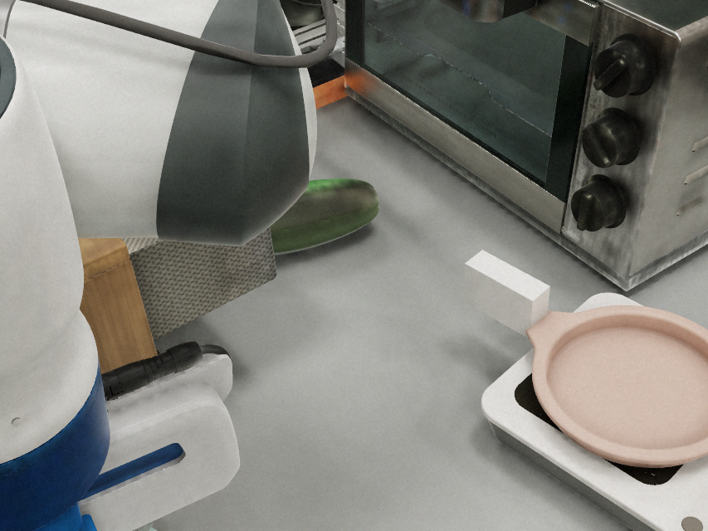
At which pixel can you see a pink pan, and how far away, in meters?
(618,367), 0.646 meters

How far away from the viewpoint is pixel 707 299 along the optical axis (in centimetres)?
74.3

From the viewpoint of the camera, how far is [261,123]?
352 millimetres

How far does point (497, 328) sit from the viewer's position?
0.733 metres

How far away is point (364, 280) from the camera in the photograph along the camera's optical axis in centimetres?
78.3

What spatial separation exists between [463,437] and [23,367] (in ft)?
1.309

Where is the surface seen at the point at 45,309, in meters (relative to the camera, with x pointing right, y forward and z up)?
(-0.097, 0.305, -0.014)

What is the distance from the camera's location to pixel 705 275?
0.763 m

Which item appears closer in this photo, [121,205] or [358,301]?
[121,205]

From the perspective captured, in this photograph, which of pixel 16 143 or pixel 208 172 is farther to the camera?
pixel 208 172

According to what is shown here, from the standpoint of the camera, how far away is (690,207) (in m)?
0.730

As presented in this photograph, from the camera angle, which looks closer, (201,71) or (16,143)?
(16,143)

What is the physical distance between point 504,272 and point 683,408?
0.144 metres

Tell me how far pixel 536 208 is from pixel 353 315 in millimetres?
176

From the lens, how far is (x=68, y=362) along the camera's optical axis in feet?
1.110

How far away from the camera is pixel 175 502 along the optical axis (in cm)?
45.1

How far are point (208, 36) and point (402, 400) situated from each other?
38.6cm

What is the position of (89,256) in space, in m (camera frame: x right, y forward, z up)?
(-0.148, 0.543, 0.005)
